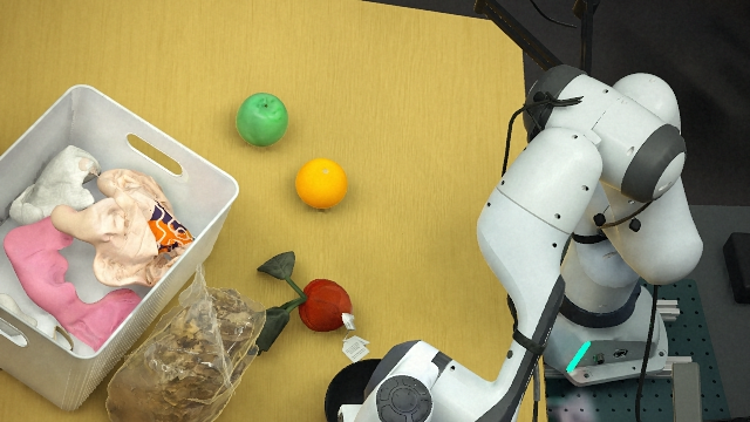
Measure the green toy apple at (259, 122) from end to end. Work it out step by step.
Physical span ≈ 8.1 cm
Edge pixels: (243, 139), (281, 101)
Apparent span = √((281 − 243)² + (139 − 101)²) = 54 px
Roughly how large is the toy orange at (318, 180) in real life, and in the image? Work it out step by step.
Physical span ≈ 7.6 cm
Edge pixels: (303, 165), (339, 201)
Apparent span = √((339 − 303)² + (201 − 165)²) = 51 px
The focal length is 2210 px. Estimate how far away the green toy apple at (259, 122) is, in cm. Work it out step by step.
Depth = focal length × physical span / apparent span = 2210 × 8.1 / 54 = 331.5 cm
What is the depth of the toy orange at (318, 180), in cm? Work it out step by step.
Depth = focal length × physical span / apparent span = 2210 × 7.6 / 51 = 329.3 cm
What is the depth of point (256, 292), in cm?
319.4
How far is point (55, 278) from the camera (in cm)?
307.3
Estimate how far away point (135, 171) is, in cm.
317.9
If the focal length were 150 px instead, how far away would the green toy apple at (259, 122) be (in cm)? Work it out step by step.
Depth = focal length × physical span / apparent span = 150 × 8.1 / 54 = 22.5 cm
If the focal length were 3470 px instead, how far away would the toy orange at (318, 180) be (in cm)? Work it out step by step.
Depth = focal length × physical span / apparent span = 3470 × 7.6 / 51 = 517.1 cm
